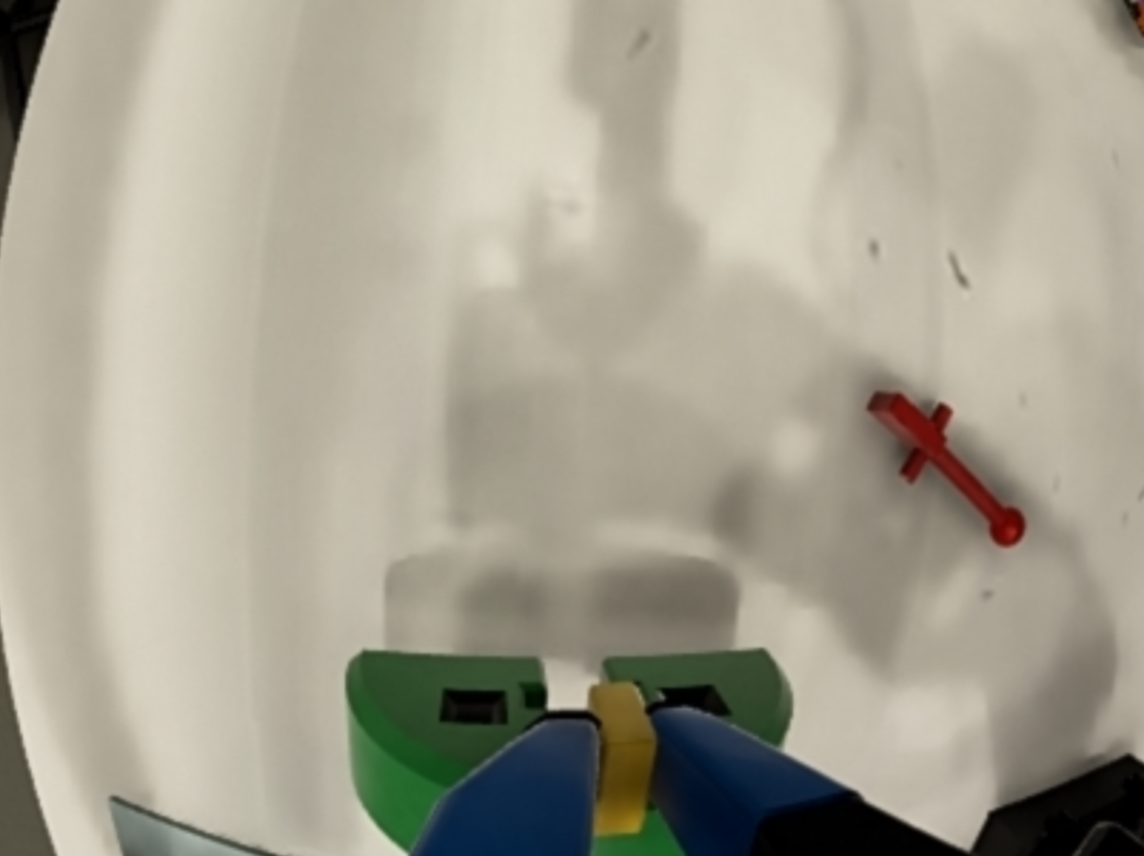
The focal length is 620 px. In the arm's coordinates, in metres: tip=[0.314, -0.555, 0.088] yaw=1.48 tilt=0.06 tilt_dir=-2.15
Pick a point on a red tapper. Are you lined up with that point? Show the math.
Red tapper: at (914, 426)
Spot straight below the gripper: (520, 574)
Offset right in the image ≈ 0.095 m
Offset up in the image ≈ 0.035 m
Image right, in the arm's axes = (cos(yaw), sin(yaw)) = (cos(1.48), sin(1.48)) = (0.091, 0.996)
Image up, in the arm's axes = (-sin(yaw), cos(yaw)) = (-0.996, 0.091)
Move = offset right × image right + offset up × image up = 0.095 × (0.091, 0.996) + 0.035 × (-0.996, 0.091) = (-0.026, 0.098) m
Target = tip + move = (0.314, -0.555) + (-0.026, 0.098) = (0.288, -0.457) m
Distance to move = √((-0.026)² + 0.098²) = 0.101 m
Lined up (within 0.02 m)? 0.101 ≥ 0.02, so no
